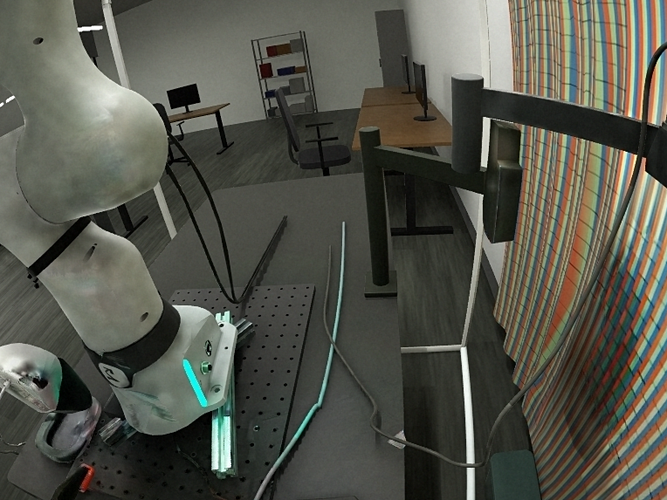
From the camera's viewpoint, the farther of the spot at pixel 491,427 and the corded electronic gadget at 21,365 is the spot at pixel 491,427.
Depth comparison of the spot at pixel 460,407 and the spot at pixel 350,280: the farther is the spot at pixel 460,407.
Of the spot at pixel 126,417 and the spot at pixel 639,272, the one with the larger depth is the spot at pixel 639,272.
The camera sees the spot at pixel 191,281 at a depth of 78.8 cm.
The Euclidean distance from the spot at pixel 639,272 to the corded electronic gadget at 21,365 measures 103.2 cm.
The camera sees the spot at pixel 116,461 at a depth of 39.3 cm.
